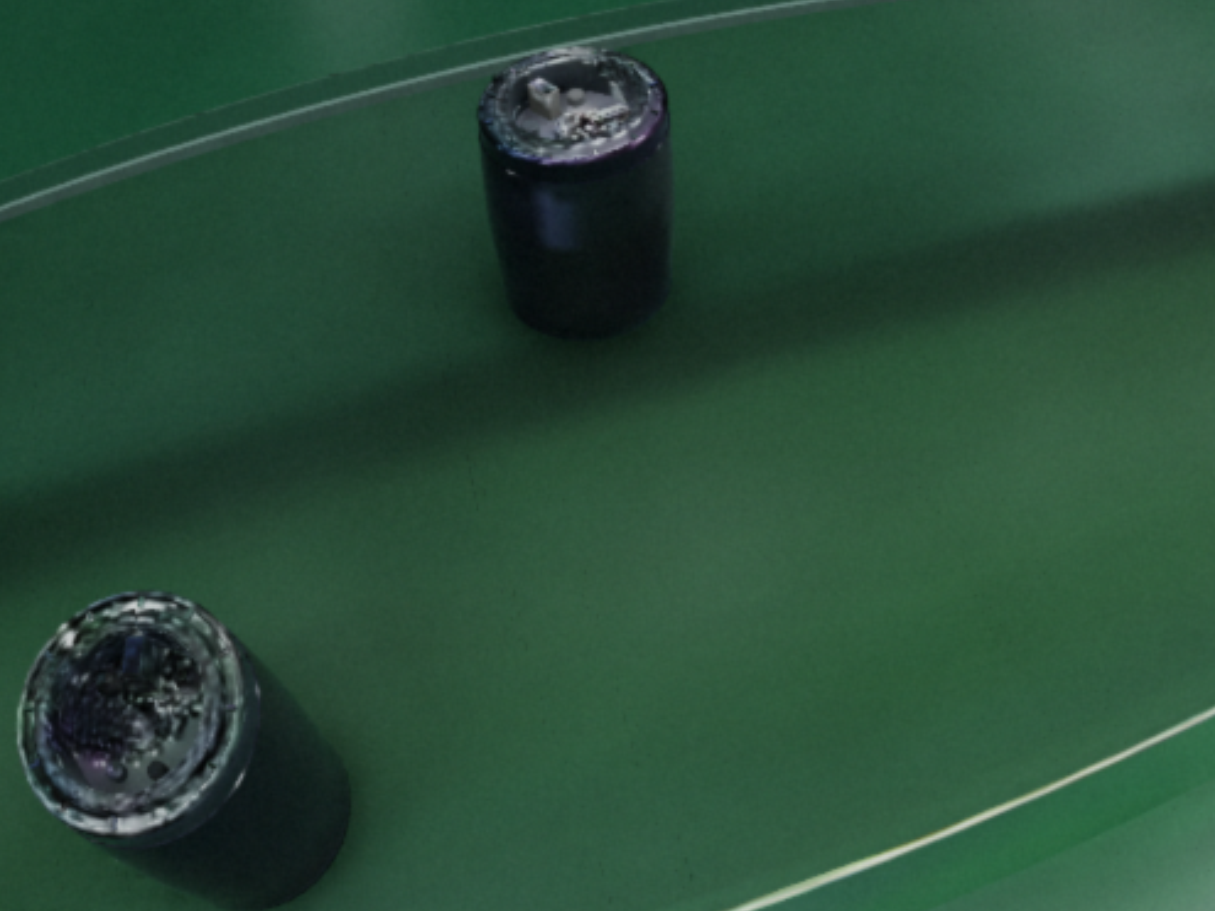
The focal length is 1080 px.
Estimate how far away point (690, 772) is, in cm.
32.5
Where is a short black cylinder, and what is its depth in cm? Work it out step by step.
Position in the image: (612, 268)
Edges: (568, 47), (591, 340)
Apparent size = sqrt((591 - 568)**2 + (340 - 47)**2) = 294 px
True size ~ 11.1 cm
Distance = focal length * true size / apparent size = 1080 * 11.1 / 294 = 40.8 cm
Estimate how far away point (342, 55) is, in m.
0.508
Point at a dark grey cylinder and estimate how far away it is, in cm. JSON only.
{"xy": [180, 772], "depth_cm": 22.8}
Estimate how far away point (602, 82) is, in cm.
37.3
